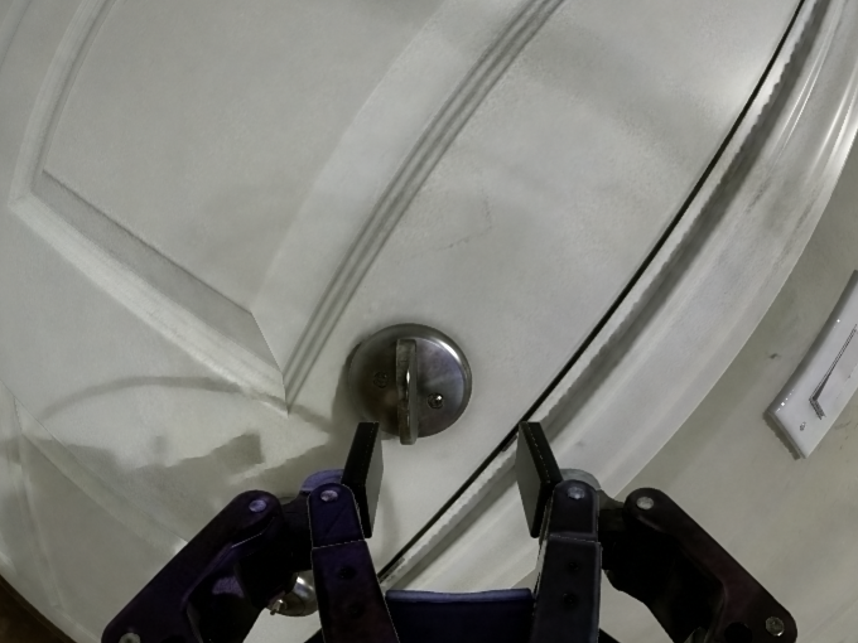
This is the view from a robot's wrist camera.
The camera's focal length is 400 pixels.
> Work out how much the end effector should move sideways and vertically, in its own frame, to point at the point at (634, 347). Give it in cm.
9.3 centimetres right / 2.4 centimetres up
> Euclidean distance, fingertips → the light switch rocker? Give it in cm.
around 28.1 centimetres
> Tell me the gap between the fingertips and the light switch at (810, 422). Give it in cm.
around 26.6 centimetres
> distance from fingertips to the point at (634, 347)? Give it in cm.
around 10.6 centimetres
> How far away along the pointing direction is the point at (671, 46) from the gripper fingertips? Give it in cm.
around 5.5 centimetres
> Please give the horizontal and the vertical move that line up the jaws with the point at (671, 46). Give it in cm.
11.6 centimetres right / 18.5 centimetres up
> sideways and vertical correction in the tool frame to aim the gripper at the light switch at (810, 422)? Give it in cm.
26.1 centimetres right / 2.6 centimetres down
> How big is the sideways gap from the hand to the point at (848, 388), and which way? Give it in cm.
30.0 centimetres right
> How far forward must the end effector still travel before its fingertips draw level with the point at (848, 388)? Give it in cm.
around 3.8 centimetres
